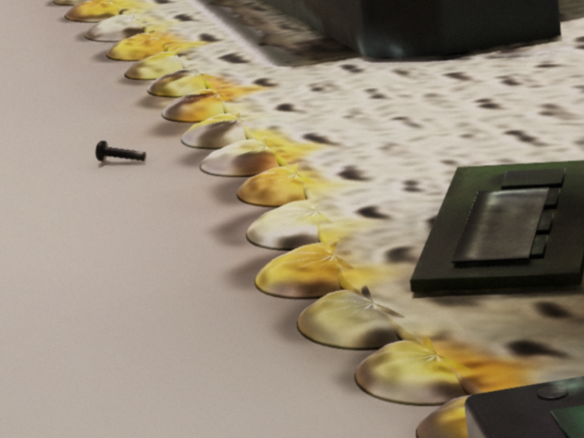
d(the small black screw at (123, 154), the spot at pixel (257, 416)):
164mm
true distance the small electronic module at (529, 221) to the spot at pixel (483, 85):
121mm
the spot at pixel (360, 84) depth:
554mm
